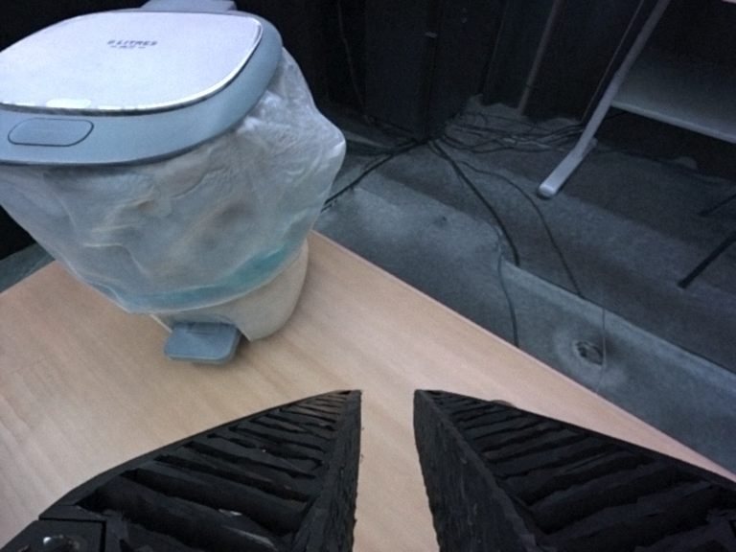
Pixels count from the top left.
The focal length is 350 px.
**quick check: the whitish container at pixel x=253, y=177 or the surface at x=9, y=545 closer to cam?**
surface at x=9, y=545

**quick check: the surface at x=216, y=493 or the surface at x=74, y=147 closer to cam?**
surface at x=216, y=493

**quick check: the surface at x=285, y=262 or the surface at x=19, y=92 closer to cam?**
surface at x=19, y=92

**quick check: the surface at x=284, y=81 or the surface at x=172, y=211 closer to cam?**
surface at x=172, y=211

**I'm wondering how far the surface at x=9, y=545 is from the whitish container at pixel x=253, y=177. In millimeters, please.**
229

